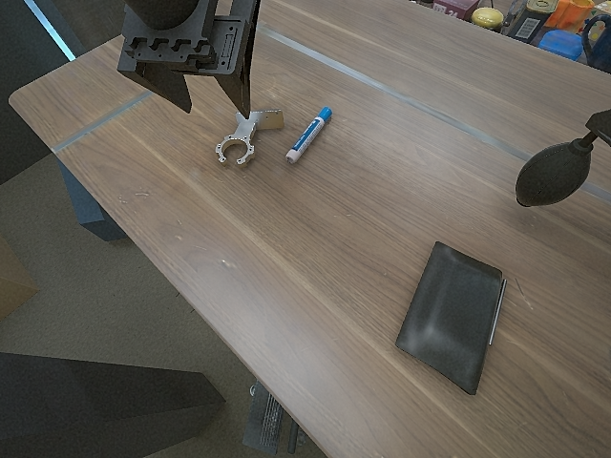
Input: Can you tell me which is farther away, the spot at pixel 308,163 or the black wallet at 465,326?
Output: the spot at pixel 308,163
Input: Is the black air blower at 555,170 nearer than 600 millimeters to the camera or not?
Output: yes
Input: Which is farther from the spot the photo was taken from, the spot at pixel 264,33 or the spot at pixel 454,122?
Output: the spot at pixel 264,33
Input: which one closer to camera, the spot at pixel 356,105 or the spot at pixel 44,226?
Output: the spot at pixel 356,105
